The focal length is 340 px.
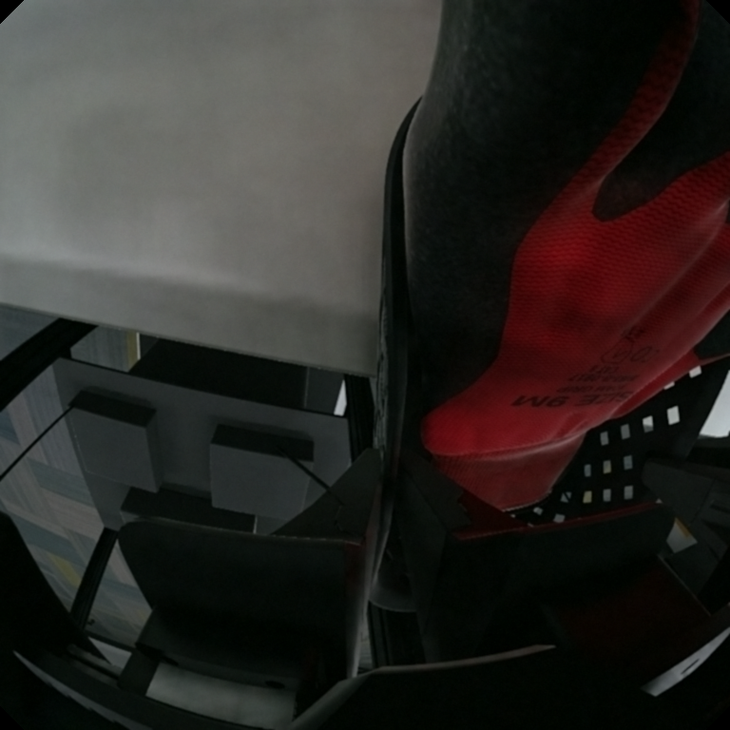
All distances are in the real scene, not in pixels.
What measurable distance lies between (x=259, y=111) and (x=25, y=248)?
0.13m

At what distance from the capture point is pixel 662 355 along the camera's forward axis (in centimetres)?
6.7

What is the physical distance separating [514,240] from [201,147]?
0.12 meters

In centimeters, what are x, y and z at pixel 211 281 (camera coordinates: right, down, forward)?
(-6.2, -3.3, 12.6)

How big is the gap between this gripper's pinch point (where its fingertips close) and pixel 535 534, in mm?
76

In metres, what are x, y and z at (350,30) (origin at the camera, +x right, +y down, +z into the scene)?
(-0.005, -0.122, 0.083)

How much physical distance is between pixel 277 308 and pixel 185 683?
0.13 m

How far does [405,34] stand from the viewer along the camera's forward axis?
85mm

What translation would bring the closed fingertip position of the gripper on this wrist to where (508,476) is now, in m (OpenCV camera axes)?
(0.055, 0.015, 0.029)

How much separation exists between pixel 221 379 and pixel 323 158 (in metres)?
0.46

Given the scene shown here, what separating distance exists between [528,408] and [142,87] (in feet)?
0.58

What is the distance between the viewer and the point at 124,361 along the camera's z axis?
0.92 meters

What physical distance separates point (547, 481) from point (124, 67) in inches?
10.48

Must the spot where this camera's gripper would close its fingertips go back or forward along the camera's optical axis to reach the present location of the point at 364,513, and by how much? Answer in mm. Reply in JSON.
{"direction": "back", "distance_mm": 45}

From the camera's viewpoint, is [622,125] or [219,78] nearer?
[622,125]

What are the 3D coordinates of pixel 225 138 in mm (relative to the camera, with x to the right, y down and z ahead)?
(-51, -83, 100)

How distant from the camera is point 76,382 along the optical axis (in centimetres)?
33.4

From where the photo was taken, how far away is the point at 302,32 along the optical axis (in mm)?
82

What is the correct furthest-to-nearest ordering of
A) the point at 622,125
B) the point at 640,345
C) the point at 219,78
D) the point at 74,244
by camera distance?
the point at 74,244, the point at 219,78, the point at 640,345, the point at 622,125

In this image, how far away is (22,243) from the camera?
100 mm

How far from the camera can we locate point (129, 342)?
89.0 cm

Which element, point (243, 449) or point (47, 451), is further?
point (47, 451)

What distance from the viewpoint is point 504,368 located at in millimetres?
67

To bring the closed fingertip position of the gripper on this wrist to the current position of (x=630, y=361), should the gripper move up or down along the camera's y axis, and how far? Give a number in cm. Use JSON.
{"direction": "up", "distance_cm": 3.3}

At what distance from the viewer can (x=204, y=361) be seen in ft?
1.76

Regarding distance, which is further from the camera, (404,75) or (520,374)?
(404,75)

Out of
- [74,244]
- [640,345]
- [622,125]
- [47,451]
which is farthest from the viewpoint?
[47,451]
